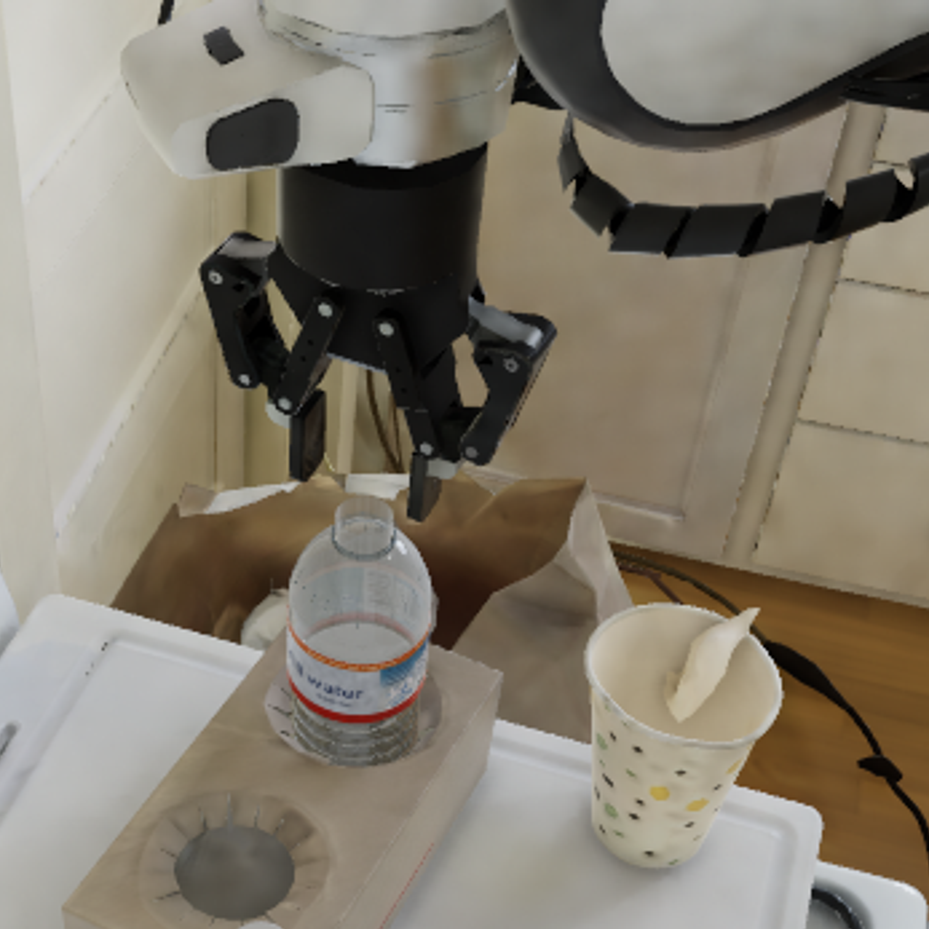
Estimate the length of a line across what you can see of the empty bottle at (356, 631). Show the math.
True span ≈ 6.3 cm
Edges: (287, 631), (427, 631)
Span in pixels = 427 - 287 = 140 px
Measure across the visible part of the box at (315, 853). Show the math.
True span ≈ 12.6 cm
Edges: (174, 765), (401, 907)
Span in pixels = √((401 - 174)² + (907 - 765)²) = 268 px
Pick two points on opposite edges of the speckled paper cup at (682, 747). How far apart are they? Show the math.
True span ≈ 13.0 cm
Edges: (682, 605), (682, 864)
Span in pixels = 864 - 605 = 259 px
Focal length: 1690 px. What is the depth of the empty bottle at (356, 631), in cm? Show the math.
Depth = focal length × true span / span in pixels = 1690 × 6.3 / 140 = 76.0 cm
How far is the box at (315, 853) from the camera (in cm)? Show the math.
Depth = focal length × true span / span in pixels = 1690 × 12.6 / 268 = 79.5 cm
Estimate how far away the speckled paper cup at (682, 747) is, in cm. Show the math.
Depth = focal length × true span / span in pixels = 1690 × 13.0 / 259 = 84.8 cm
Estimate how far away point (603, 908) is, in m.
0.81
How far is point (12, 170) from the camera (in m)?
0.99
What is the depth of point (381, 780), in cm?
76.8
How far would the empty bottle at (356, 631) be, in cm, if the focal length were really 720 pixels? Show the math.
Depth = focal length × true span / span in pixels = 720 × 6.3 / 140 = 32.4 cm
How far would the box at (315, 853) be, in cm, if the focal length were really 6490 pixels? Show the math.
Depth = focal length × true span / span in pixels = 6490 × 12.6 / 268 = 305.1 cm
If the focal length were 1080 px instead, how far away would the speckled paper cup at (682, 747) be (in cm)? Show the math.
Depth = focal length × true span / span in pixels = 1080 × 13.0 / 259 = 54.2 cm
